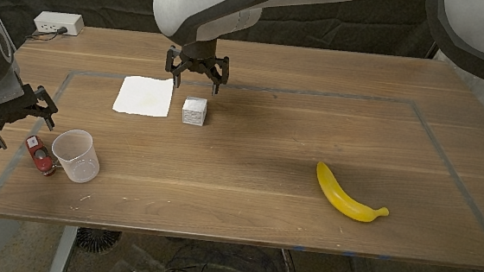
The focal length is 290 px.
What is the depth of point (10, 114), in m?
0.559
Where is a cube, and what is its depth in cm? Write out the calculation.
Position in the image: (192, 110)
Edges: (191, 124), (196, 97)
Span in pixels = √((196 − 191)² + (124 − 97)²) = 27 px
Real span ≈ 7.1 cm
Distance = focal length × real span / span in pixels = 290 × 7.1 / 27 = 76.3 cm
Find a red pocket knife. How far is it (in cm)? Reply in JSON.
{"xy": [48, 169], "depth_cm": 63.4}
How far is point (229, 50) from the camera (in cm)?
102.7
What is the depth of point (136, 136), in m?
0.742
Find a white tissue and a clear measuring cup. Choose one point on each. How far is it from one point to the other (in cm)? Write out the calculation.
White tissue: pixel (149, 92), depth ≈ 85.1 cm
Clear measuring cup: pixel (72, 142), depth ≈ 63.5 cm
Gap in the image plane ≈ 18.7 cm
Depth gap = 85.1 − 63.5 = 21.6 cm
Straight-line distance = √(gap in the image plane² + depth gap²) = √(18.7² + 21.6²) = 28.6 cm
